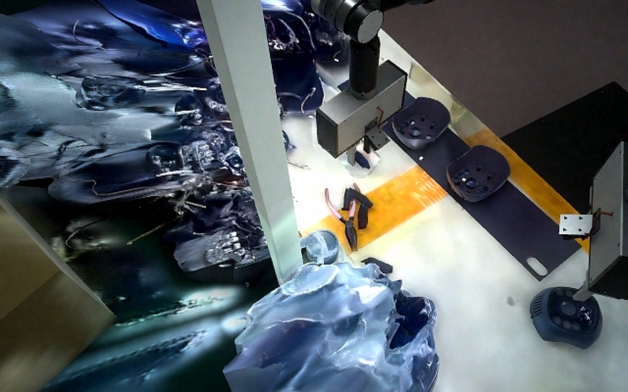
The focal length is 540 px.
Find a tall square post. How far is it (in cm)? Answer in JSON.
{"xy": [240, 88], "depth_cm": 42.2}
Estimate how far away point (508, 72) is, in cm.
203.9
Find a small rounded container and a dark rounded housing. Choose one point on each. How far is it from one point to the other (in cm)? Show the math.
Small rounded container: pixel (324, 239), depth: about 79.3 cm
Dark rounded housing: pixel (569, 326), depth: about 76.7 cm
Difference in the image plane: about 37.2 cm
Depth difference = 79.3 - 76.7 = 2.6 cm
Total distance = sqrt(difference in the image plane^2 + depth difference^2) = sqrt(37.2^2 + 2.6^2) = 37.3 cm
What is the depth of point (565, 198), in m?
1.320
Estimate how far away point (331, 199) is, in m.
0.939
